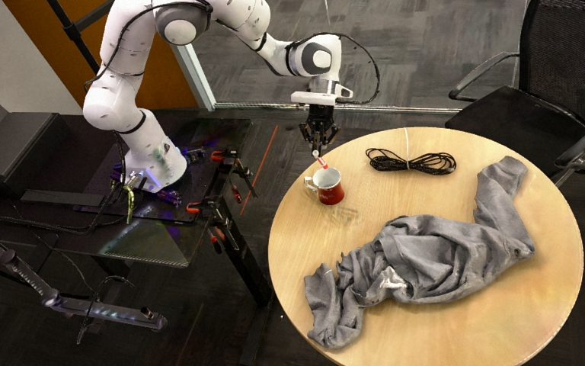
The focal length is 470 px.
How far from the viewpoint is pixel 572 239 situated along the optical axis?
1318 millimetres

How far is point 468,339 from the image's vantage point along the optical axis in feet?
3.96

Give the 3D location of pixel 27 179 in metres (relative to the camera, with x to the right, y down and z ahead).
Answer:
(-0.951, -0.012, 1.680)

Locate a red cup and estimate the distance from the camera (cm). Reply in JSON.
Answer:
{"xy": [324, 184], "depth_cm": 162.0}

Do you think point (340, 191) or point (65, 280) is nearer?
point (340, 191)

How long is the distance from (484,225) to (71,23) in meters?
1.42

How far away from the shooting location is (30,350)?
2.35 meters

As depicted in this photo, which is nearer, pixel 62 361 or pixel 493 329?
pixel 493 329

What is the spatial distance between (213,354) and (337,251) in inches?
39.75

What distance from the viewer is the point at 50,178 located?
1.70m

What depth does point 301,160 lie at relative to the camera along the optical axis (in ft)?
9.13

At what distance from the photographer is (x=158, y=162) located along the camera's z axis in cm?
141.9

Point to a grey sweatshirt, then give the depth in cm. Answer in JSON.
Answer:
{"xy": [406, 244], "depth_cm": 132.6}

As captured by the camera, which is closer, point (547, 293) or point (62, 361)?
point (547, 293)

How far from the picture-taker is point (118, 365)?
2.20 m

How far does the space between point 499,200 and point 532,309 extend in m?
0.34

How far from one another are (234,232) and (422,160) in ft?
2.37

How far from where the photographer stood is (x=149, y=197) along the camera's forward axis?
151.0cm

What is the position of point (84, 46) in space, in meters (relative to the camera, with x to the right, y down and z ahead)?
(-0.685, -0.447, 1.542)
